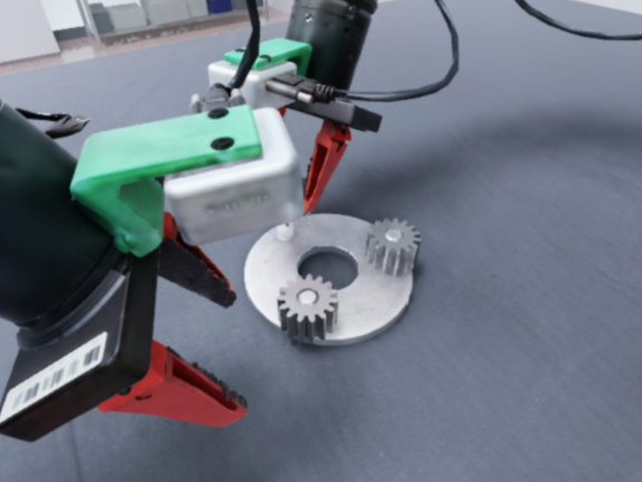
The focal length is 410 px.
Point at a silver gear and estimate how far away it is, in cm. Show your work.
Pixel: (375, 243)
Endpoints: (385, 273), (398, 221)
Size in pixels = √((398 - 385)² + (273 - 221)²) = 54 px
True size ≈ 4.4 cm
Depth = focal length × true size / size in pixels = 410 × 4.4 / 54 = 33.4 cm
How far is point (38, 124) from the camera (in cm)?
54.6
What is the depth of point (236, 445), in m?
0.241
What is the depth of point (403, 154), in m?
0.480
